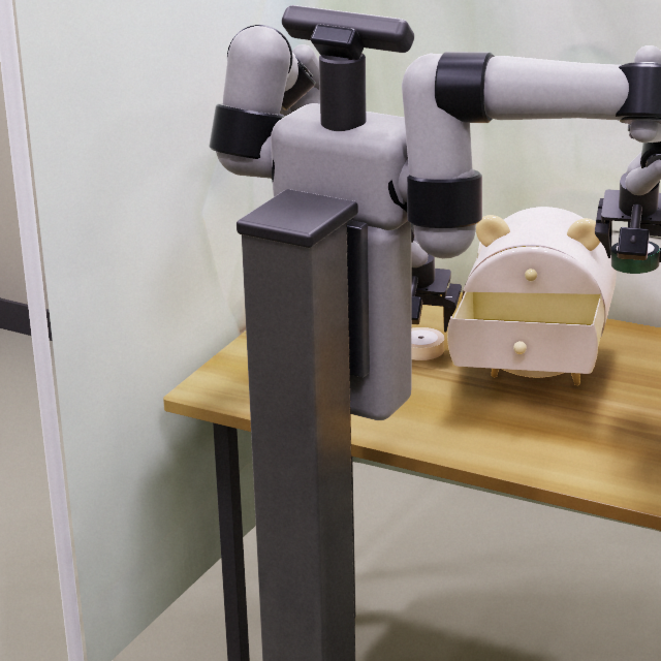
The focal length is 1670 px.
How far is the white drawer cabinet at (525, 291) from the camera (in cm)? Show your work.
Real size ≈ 23.4 cm
Endpoints: (468, 277), (608, 313)
Apparent size = √((608 - 468)² + (313 - 277)²) = 145 px
Depth = focal length · real size / apparent size = 1670 · 23.4 / 145 = 269.5 cm
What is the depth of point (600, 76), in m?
2.030
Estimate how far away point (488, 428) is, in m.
2.578
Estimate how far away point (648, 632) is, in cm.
333.7
